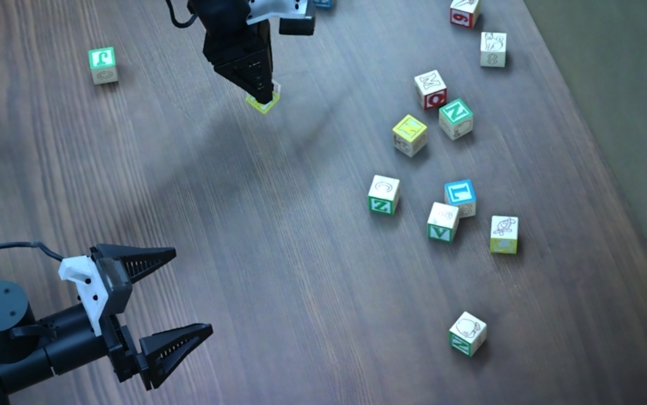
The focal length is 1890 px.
Please compute the straight-line distance between the green topped block at <100, 64> and the alphabet block at <404, 135>. Answer in m. Just the number.
Answer: 0.38
Depth to the green topped block at <100, 64>, please. Answer in m. Just the number.
Answer: 2.28
Could you tell me how far apart the spot at <15, 401> and the spot at <191, 172> really are? Answer in m. Just the number.
Answer: 0.35
The alphabet block at <404, 135> — depth? Answer in m. Just the number.
Answer: 2.20
dist the spot at <112, 180> to the spot at <524, 141>? Answer in m. Just the number.
Answer: 0.49
how far away is the spot at <557, 322> from the camera in this shot
Answer in m. Just the number.
Answer: 2.08
please estimate depth for the spot at <269, 102>
Answer in m. Just the number.
Answer: 2.21
How far away from the viewer does the spot at <524, 141> sit? Answer in m. Just the number.
Answer: 2.22
